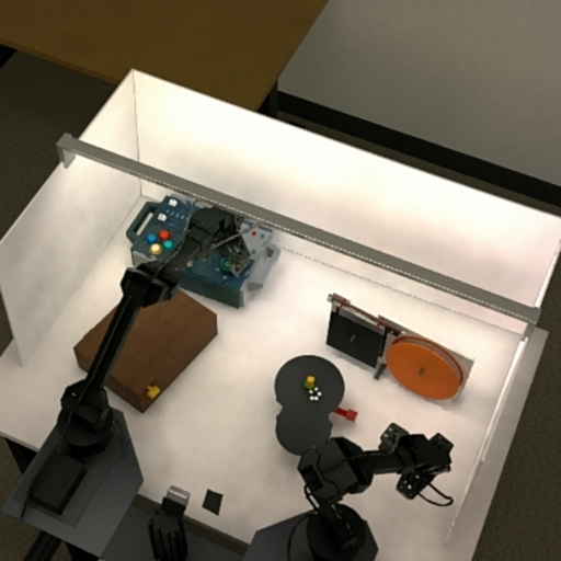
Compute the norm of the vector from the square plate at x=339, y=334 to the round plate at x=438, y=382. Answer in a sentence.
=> Taking depth into account, the square plate at x=339, y=334 and the round plate at x=438, y=382 are 0.9 feet apart.
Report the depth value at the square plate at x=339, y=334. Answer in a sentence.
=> The camera is separated from the square plate at x=339, y=334 by 7.7 feet.
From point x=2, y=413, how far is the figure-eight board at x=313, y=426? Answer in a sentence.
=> The actual distance between point x=2, y=413 and the figure-eight board at x=313, y=426 is close to 2.5 feet.
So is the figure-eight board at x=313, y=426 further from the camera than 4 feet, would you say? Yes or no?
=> Yes.
